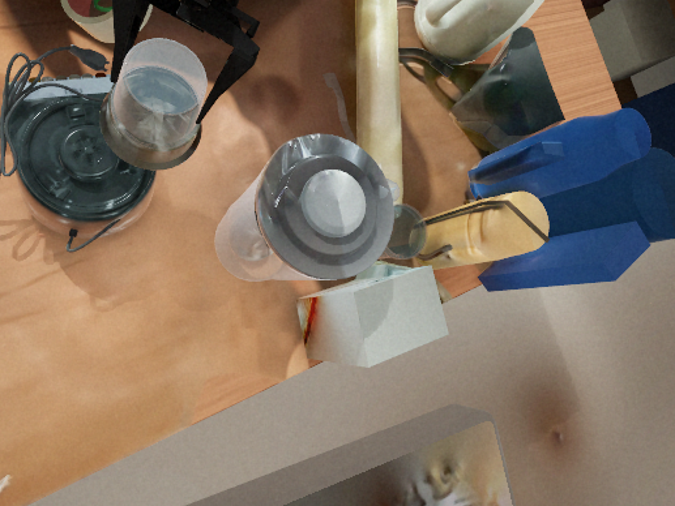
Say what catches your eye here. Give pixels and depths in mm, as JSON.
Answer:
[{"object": "clear blender cup", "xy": [153, 93], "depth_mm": 408}, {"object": "light grey box", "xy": [340, 314], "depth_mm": 599}, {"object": "blue bottle", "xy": [550, 151], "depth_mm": 697}, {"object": "clear blender jar", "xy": [324, 214], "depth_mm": 452}]

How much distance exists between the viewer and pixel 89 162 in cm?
50.5

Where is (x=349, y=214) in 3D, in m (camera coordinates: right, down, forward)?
(0.010, -0.035, 0.463)

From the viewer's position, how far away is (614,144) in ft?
2.160

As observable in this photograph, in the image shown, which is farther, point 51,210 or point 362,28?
point 362,28

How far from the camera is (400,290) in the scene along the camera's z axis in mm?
587

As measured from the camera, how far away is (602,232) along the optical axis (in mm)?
729

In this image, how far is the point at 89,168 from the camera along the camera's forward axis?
50.2 cm

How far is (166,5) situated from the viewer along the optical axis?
42.7cm

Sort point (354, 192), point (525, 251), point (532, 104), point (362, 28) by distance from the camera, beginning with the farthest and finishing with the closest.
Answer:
1. point (532, 104)
2. point (362, 28)
3. point (525, 251)
4. point (354, 192)

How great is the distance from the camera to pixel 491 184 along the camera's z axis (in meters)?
0.832

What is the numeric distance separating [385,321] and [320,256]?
14.7 cm

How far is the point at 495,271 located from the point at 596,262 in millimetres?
186

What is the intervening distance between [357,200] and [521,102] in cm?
49.8

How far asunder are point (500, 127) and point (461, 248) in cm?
27.4

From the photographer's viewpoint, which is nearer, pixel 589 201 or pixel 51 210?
pixel 51 210

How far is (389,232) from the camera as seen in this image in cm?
50.1

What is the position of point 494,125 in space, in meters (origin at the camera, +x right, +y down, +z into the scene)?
(0.264, -0.216, 0.862)
